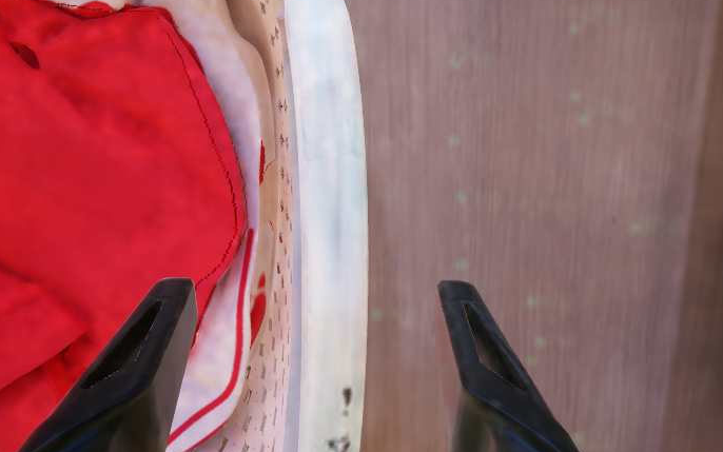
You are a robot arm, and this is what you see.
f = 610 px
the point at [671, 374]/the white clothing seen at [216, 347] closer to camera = The white clothing seen at [216, 347]
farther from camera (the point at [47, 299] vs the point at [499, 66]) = The point at [499, 66]
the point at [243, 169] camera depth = 19.6 centimetres
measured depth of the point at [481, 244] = 25.8 centimetres
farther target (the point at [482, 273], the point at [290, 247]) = The point at [482, 273]
